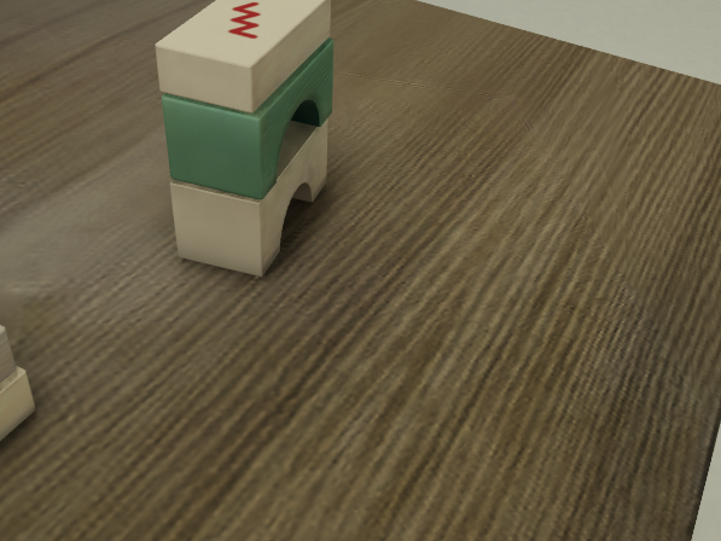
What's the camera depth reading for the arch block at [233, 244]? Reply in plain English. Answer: The arch block at [233, 244] has a depth from the camera of 11.0 inches.
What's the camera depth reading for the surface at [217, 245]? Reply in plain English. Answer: The surface at [217, 245] has a depth from the camera of 11.1 inches.
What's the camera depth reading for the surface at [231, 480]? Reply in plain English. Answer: The surface at [231, 480] has a depth from the camera of 8.8 inches.
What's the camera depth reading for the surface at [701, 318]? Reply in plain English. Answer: The surface at [701, 318] has a depth from the camera of 11.0 inches.
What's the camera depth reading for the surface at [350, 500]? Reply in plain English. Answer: The surface at [350, 500] has a depth from the camera of 8.6 inches.
